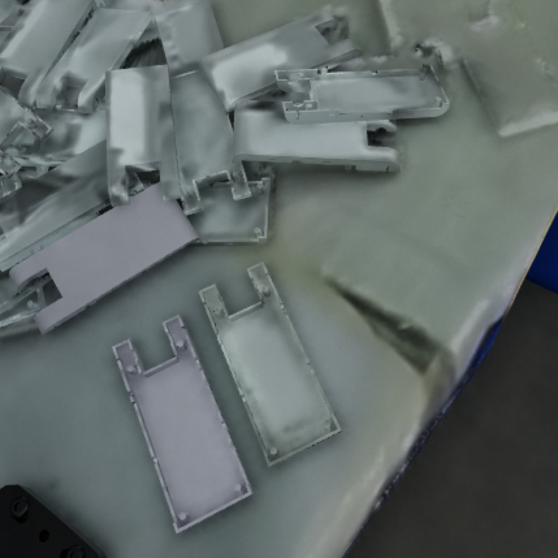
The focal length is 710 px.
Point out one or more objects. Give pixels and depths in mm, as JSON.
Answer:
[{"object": "white handle cover", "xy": [199, 493], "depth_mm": 380}]

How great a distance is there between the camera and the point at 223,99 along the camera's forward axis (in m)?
0.441

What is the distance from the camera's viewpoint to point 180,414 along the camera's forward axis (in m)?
0.396

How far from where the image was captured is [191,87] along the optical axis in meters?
0.465

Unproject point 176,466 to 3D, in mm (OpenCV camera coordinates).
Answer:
(-54, 95, 386)

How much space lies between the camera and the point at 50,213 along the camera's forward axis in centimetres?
42.1

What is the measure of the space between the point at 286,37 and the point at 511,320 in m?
0.356

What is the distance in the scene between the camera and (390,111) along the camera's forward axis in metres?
0.434

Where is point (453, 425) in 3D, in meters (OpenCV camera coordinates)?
(0.153, 0.125, 0.640)

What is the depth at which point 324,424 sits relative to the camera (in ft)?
1.231

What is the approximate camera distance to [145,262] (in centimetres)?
41.1

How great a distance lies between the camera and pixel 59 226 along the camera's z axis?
1.367 ft
